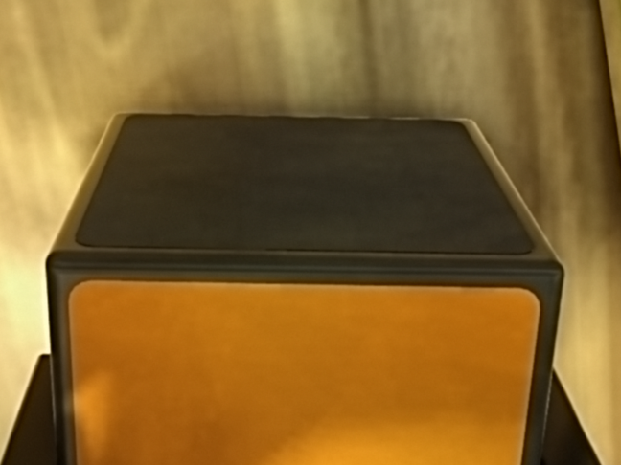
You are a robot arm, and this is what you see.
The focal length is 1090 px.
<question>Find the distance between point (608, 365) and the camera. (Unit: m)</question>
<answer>0.187 metres</answer>
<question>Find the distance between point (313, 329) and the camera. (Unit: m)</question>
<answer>0.114 metres</answer>
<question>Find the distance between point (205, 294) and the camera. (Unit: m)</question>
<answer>0.112 metres</answer>
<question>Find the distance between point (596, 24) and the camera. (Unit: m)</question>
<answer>0.164 metres</answer>
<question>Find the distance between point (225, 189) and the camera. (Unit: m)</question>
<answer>0.129 metres</answer>
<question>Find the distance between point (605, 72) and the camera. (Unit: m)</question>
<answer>0.167 metres</answer>
